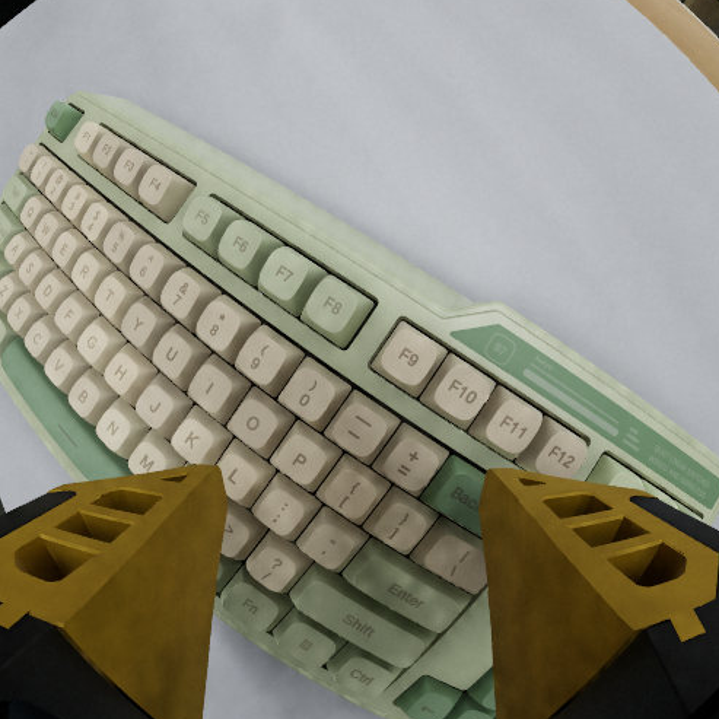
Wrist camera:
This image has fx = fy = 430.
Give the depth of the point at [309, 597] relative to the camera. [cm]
13 centimeters from the camera.
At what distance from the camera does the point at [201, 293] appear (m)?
Estimated at 0.14 meters.
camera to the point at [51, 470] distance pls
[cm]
About 17 centimeters from the camera.
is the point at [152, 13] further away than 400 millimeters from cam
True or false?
false
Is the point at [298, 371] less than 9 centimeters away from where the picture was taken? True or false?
false
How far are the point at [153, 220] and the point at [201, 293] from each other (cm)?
About 4 centimeters apart.
